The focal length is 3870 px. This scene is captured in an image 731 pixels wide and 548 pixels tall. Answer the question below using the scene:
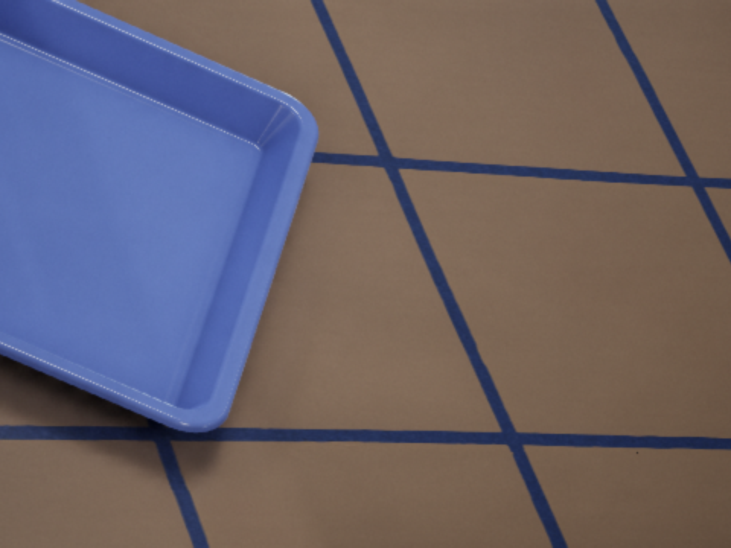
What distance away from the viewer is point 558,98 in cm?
264.3

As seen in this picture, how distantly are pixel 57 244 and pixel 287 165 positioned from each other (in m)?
0.174

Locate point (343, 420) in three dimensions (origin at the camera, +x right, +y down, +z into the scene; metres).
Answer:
(-0.013, 0.088, 2.325)

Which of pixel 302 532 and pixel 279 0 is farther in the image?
pixel 279 0

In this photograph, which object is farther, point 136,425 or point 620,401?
point 620,401

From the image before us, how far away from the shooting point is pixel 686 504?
2.391 m

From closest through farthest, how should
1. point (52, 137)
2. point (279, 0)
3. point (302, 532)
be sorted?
point (302, 532)
point (52, 137)
point (279, 0)

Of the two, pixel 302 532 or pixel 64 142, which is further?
pixel 64 142

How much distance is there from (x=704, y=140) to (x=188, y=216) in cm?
44.2

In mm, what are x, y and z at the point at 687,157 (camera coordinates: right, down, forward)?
(220, -80, 2651)

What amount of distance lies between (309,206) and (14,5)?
22.7cm

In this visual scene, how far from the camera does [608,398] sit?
7.990 feet

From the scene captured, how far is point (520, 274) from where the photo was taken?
249.0 cm

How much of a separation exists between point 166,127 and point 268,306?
0.155 metres

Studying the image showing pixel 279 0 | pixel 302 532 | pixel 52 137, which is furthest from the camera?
pixel 279 0

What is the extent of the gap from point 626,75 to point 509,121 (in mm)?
128

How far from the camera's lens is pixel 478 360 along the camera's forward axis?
241.4 centimetres

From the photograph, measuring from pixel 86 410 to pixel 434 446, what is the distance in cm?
22.6

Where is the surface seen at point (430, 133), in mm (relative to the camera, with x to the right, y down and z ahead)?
(43, -93, 2560)

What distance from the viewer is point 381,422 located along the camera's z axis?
233.7 centimetres

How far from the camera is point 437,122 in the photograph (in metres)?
2.571

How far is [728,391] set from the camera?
2486 millimetres

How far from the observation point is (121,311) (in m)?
2.315
